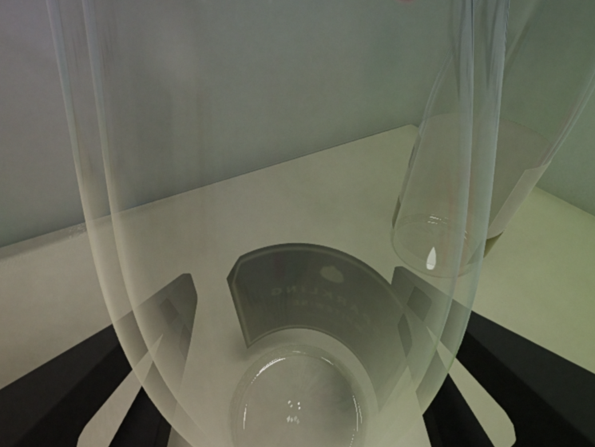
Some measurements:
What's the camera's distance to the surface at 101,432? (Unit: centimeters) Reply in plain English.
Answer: The z-distance from the camera to the surface at 101,432 is 15.6 centimetres.
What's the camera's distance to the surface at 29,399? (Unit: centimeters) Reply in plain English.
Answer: The z-distance from the camera to the surface at 29,399 is 5.0 centimetres.
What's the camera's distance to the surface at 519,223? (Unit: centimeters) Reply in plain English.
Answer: The z-distance from the camera to the surface at 519,223 is 27.3 centimetres.
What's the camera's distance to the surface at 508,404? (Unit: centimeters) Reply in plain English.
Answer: The z-distance from the camera to the surface at 508,404 is 5.6 centimetres.
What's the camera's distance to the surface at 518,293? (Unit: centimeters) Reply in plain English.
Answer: The z-distance from the camera to the surface at 518,293 is 21.9 centimetres.
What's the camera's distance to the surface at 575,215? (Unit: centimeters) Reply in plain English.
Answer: The z-distance from the camera to the surface at 575,215 is 28.1 centimetres.
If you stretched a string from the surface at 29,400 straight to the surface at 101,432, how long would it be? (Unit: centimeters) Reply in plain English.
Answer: Measured point to point, the surface at 29,400 and the surface at 101,432 are 14.9 centimetres apart.
